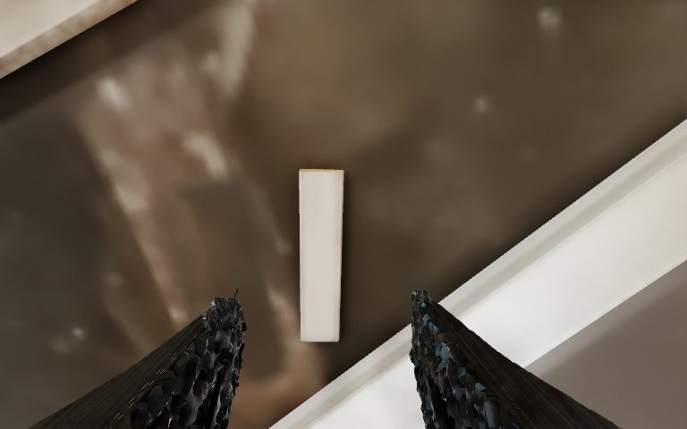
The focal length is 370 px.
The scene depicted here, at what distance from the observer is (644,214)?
14.2 cm

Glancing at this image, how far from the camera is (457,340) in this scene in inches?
2.80

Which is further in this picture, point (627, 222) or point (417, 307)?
point (627, 222)

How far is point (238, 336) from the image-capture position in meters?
0.096

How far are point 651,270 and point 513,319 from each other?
5.9 cm

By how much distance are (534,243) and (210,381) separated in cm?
13.7

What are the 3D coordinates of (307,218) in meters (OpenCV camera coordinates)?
(-0.015, 0.002, 0.153)

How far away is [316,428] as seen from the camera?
17.1cm

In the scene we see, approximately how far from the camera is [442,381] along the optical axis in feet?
0.236

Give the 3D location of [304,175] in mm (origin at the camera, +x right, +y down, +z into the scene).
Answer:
(-16, -16, 148)

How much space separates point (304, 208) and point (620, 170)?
132mm

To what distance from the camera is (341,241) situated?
15.8 centimetres

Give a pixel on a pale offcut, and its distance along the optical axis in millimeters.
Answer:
(316, 281), 162 millimeters

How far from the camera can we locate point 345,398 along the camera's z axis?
0.546ft

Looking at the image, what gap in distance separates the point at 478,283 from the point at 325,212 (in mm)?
75

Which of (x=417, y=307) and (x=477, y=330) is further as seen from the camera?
(x=477, y=330)

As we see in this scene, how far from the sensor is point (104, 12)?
0.419ft
